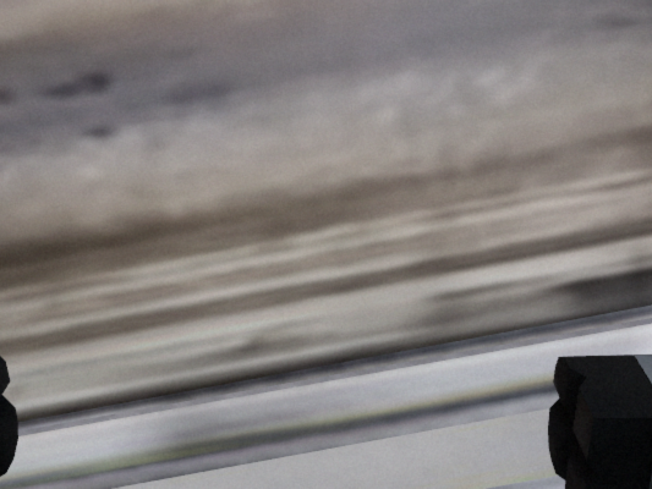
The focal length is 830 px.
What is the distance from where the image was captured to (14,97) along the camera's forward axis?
0.773ft

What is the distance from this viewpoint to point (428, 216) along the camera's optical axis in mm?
243

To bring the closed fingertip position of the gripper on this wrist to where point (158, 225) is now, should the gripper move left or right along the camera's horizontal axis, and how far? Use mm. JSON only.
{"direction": "left", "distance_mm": 43}

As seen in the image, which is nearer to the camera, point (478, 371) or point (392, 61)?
point (392, 61)

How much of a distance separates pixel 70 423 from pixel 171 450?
34 millimetres

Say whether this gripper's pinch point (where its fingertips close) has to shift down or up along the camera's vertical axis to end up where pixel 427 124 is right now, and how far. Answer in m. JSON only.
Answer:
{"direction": "up", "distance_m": 0.056}

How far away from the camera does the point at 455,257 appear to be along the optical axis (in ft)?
0.807

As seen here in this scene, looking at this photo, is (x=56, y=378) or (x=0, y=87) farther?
(x=56, y=378)

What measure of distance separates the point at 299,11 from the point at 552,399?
141mm

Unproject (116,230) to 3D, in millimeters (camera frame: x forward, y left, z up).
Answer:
(245, 62, 4)

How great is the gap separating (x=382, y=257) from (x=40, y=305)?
0.341ft

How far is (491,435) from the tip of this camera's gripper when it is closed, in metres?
0.132

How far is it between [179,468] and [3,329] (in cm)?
7.0

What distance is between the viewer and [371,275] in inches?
9.75

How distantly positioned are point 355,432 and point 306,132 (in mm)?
96

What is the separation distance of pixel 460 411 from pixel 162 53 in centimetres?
14.1

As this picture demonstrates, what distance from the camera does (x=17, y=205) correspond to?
0.244 m

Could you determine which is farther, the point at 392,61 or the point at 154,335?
the point at 154,335

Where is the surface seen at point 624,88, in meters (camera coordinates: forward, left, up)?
(0.233, -0.084, 0.044)

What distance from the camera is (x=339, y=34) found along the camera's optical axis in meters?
0.230

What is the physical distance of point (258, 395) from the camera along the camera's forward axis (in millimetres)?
261

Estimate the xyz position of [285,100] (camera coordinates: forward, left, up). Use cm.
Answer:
(23.5, 1.1, 4.1)

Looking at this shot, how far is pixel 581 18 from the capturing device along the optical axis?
22.8 cm

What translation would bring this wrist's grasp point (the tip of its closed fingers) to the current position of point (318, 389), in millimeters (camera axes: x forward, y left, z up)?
(139, -4, -24)

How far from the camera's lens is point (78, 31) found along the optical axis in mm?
231
